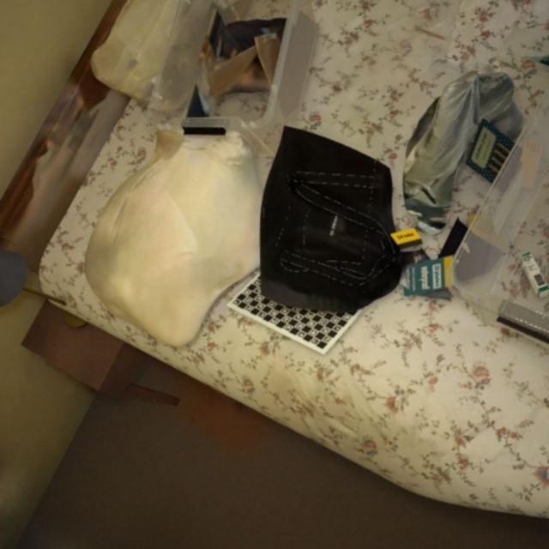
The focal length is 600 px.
Tell me the distance between the camera and the white pillow at (174, 280). Measure in m. Digits only.

1.55

Quick one: depth of the surface at (199, 190) (m)? Digits only.

1.58

How far away from the viewer does the grey bag at (485, 94) sit (m)? Digits only.

1.41

Am I right that the brown cardboard at (223, 73) is closer to the camera than the small white box at (527, 265), or not? (yes/no)

no

Determine the distance from the grey bag at (485, 94) to the white pillow at (174, 280). Measure in m. Digits only.

0.89

Report the depth value at the black bag at (335, 198). Measure in m. Digits only.

1.56

How far into the scene is the surface at (290, 168), counting from the camera (m)? Digits only.

1.54

how far past the surface at (165, 304) is the surface at (92, 352), depth-wise
Measure in m. Digits only.

0.43

